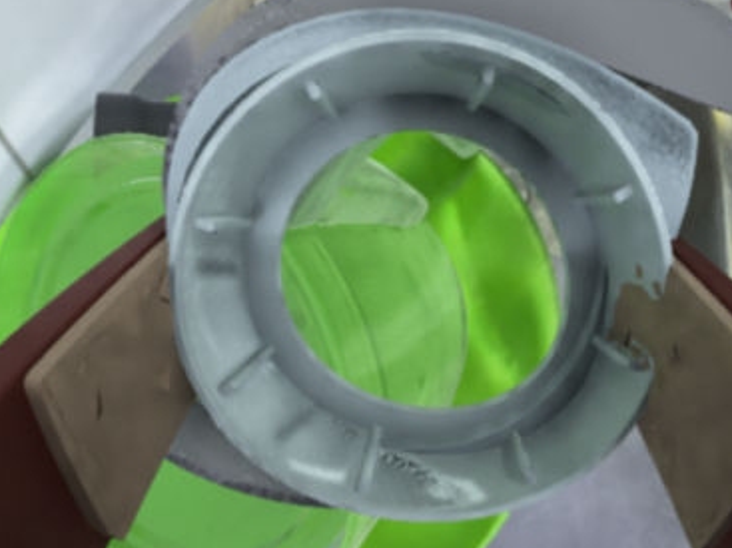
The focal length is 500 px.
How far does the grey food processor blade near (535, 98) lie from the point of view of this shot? approx. 5.7cm
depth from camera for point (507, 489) approx. 6.3cm
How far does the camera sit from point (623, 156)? approx. 5.1cm
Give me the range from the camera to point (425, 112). approx. 7.2cm
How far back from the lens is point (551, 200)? approx. 7.2cm
